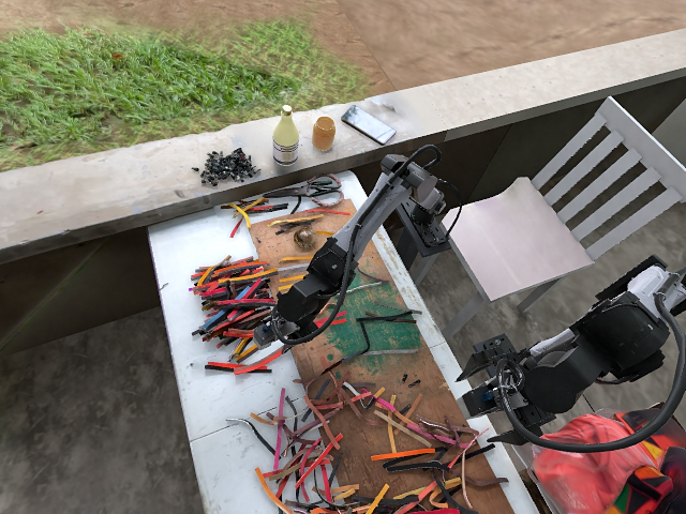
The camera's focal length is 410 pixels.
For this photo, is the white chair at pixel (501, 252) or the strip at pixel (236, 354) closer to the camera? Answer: The strip.
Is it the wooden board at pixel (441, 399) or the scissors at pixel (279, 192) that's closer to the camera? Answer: The wooden board.
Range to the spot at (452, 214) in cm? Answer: 146.5 cm.
